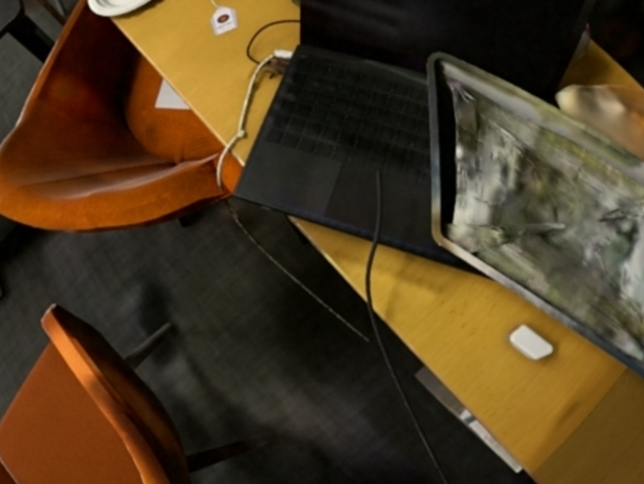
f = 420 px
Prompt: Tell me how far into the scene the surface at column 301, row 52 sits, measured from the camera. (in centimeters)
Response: Roughly 46.0 cm.

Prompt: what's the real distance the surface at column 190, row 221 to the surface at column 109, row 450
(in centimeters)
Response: Roughly 74.2 cm.

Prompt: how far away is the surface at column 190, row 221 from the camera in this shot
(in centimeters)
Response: Roughly 124.9 cm.

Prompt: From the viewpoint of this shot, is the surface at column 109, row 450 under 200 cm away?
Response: Yes.

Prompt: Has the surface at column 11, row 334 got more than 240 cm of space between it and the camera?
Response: No.

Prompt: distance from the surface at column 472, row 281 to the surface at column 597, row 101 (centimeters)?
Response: Roughly 25.2 cm.

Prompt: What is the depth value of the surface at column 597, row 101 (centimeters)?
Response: Roughly 38.7 cm.

